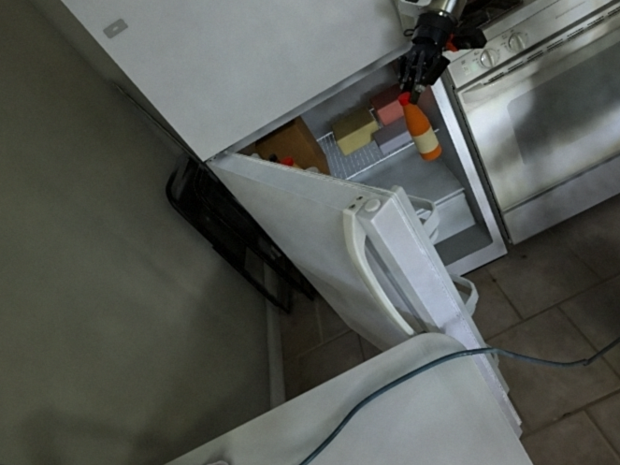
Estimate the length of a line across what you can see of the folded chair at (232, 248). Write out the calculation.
Real span ~ 83.4 cm
Opposite edges: (173, 168), (274, 305)
Apparent span = sqrt((274 - 173)**2 + (305 - 168)**2) = 170 px
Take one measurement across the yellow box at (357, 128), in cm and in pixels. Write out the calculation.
Real span ~ 17.8 cm
Opposite edges: (335, 142), (374, 119)
Apparent span = sqrt((374 - 335)**2 + (142 - 119)**2) = 45 px
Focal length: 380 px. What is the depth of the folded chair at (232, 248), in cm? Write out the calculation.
Distance from the camera = focal length * real span / apparent span = 380 * 83.4 / 170 = 186.4 cm
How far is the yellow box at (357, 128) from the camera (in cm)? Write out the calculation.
Distance from the camera = focal length * real span / apparent span = 380 * 17.8 / 45 = 150.3 cm
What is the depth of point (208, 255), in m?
1.683
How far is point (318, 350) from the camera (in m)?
1.700
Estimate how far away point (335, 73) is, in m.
1.000
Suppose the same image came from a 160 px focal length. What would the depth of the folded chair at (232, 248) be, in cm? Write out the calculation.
Distance from the camera = focal length * real span / apparent span = 160 * 83.4 / 170 = 78.5 cm
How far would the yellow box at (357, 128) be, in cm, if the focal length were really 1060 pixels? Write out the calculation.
Distance from the camera = focal length * real span / apparent span = 1060 * 17.8 / 45 = 419.3 cm
